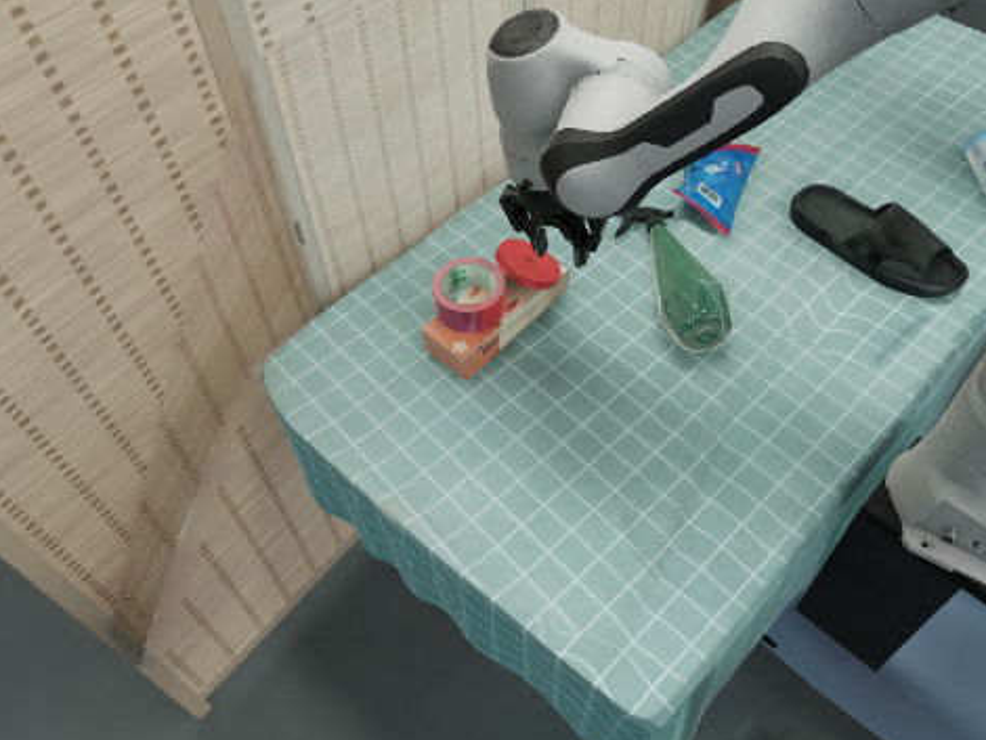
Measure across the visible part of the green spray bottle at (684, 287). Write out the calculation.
Physical size ~ 8.9 cm
Edges: (659, 312), (705, 268)
Apparent size = sqrt((705 - 659)**2 + (312 - 268)**2) = 64 px
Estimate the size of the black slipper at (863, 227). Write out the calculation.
Physical size ~ 27.2 cm
Edges: (803, 187), (956, 289)
Apparent size = sqrt((956 - 803)**2 + (289 - 187)**2) = 184 px
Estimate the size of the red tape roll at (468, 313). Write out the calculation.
Physical size ~ 10.9 cm
Edges: (469, 257), (469, 332)
Apparent size = 332 - 257 = 75 px
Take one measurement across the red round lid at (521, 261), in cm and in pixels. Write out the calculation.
Physical size ~ 9.7 cm
Edges: (497, 248), (558, 281)
Apparent size = sqrt((558 - 497)**2 + (281 - 248)**2) = 69 px
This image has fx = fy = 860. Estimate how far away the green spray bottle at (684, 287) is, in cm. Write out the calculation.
Distance = focal length * physical size / apparent size = 860 * 8.9 / 64 = 119.6 cm
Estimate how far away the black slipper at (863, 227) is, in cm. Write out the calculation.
Distance = focal length * physical size / apparent size = 860 * 27.2 / 184 = 127.1 cm
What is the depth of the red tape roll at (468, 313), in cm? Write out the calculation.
Distance = focal length * physical size / apparent size = 860 * 10.9 / 75 = 125.0 cm
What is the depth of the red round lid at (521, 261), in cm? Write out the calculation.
Distance = focal length * physical size / apparent size = 860 * 9.7 / 69 = 120.9 cm
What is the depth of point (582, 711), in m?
1.04
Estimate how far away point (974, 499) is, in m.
0.94
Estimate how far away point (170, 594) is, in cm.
137.4
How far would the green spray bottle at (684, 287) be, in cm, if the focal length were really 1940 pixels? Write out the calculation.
Distance = focal length * physical size / apparent size = 1940 * 8.9 / 64 = 269.8 cm
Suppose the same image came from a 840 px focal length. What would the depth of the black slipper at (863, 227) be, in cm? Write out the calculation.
Distance = focal length * physical size / apparent size = 840 * 27.2 / 184 = 124.2 cm
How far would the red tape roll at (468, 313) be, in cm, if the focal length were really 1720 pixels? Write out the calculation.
Distance = focal length * physical size / apparent size = 1720 * 10.9 / 75 = 250.0 cm
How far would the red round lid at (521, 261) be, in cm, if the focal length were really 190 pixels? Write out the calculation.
Distance = focal length * physical size / apparent size = 190 * 9.7 / 69 = 26.7 cm
